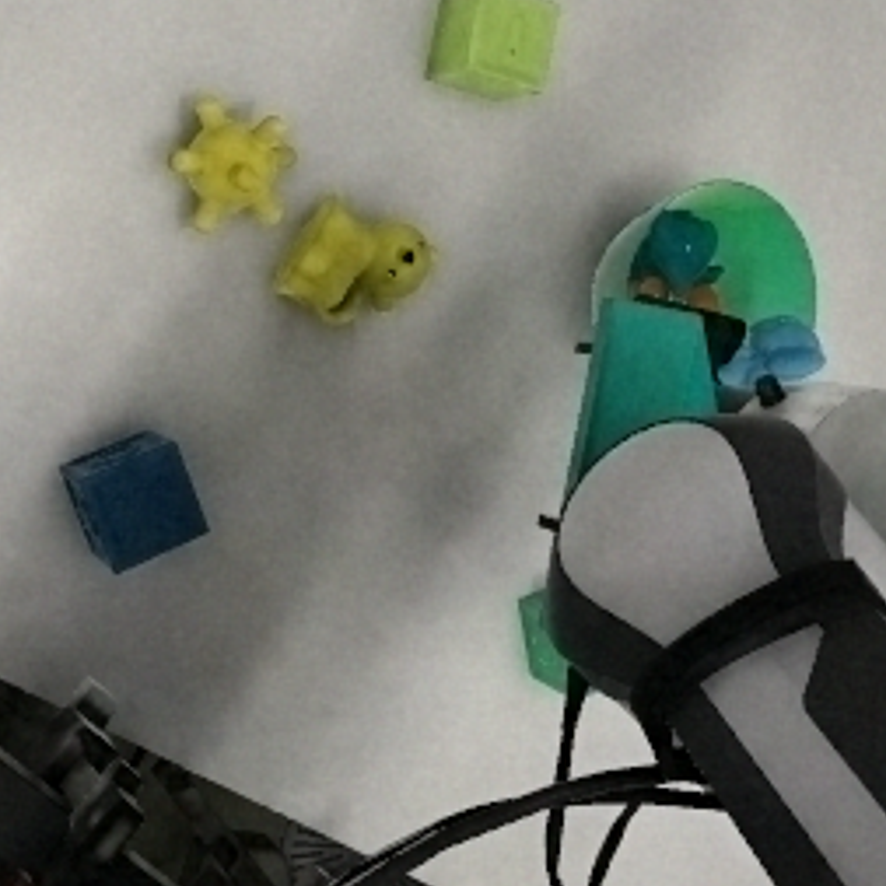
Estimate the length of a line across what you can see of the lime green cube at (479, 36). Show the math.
True size: about 7.5 cm
Edges: (434, 27), (552, 51)
Size in the image = sqrt((552 - 434)^2 + (51 - 27)^2) = 120 px
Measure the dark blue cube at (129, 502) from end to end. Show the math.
True size: about 6.3 cm
Edges: (80, 522), (188, 479)
Size in the image = sqrt((188 - 80)^2 + (522 - 479)^2) = 116 px
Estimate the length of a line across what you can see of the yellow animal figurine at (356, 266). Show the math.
True size: about 7.1 cm
Edges: (301, 232), (405, 296)
Size in the image = sqrt((405 - 301)^2 + (296 - 232)^2) = 122 px
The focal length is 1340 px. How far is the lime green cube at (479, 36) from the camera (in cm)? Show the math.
Distance from the camera = focal length * true size / size in the image = 1340 * 7.5 / 120 = 83.8 cm
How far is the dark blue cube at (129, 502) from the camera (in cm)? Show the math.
Distance from the camera = focal length * true size / size in the image = 1340 * 6.3 / 116 = 72.8 cm
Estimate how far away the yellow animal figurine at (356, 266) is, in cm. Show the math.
Distance from the camera = focal length * true size / size in the image = 1340 * 7.1 / 122 = 78.0 cm
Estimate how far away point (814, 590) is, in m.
0.33
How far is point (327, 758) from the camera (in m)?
0.81
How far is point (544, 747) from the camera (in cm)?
88.4
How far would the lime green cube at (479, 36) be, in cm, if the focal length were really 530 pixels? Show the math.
Distance from the camera = focal length * true size / size in the image = 530 * 7.5 / 120 = 33.1 cm
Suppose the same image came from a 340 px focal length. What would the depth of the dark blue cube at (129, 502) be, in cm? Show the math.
Distance from the camera = focal length * true size / size in the image = 340 * 6.3 / 116 = 18.5 cm
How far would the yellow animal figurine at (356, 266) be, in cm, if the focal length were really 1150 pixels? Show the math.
Distance from the camera = focal length * true size / size in the image = 1150 * 7.1 / 122 = 66.9 cm
